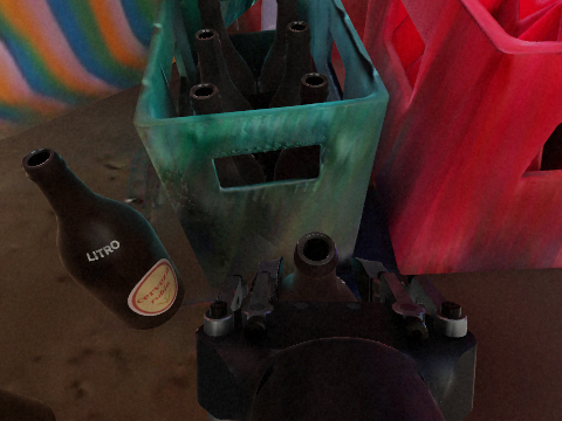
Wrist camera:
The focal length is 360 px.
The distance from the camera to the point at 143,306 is 42.3 cm.
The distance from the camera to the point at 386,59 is 49.9 cm.
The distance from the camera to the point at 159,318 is 46.2 cm.
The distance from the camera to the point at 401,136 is 45.9 cm.
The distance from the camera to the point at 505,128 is 28.9 cm.
